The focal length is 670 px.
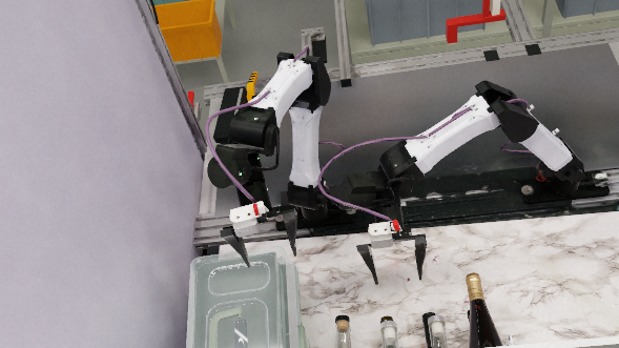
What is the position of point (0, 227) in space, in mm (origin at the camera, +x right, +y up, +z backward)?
(-387, -67, -853)

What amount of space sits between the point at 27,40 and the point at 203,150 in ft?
2.944

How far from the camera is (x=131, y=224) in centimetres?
129.3

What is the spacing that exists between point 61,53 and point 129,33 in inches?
13.67

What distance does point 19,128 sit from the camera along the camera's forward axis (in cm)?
93.0

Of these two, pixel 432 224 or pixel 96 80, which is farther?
pixel 432 224

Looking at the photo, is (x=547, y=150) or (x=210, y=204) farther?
(x=210, y=204)

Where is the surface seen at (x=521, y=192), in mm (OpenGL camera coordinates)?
(519, -46, -1621)

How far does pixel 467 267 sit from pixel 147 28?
911 millimetres

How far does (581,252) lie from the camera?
1.494 meters

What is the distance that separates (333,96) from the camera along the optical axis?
1939 mm

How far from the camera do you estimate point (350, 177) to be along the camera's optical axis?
1.339m

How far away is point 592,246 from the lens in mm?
1500

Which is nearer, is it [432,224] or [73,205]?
[73,205]

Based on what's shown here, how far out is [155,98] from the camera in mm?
1531

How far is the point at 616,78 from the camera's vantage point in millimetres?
1814

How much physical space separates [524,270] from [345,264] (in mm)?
409
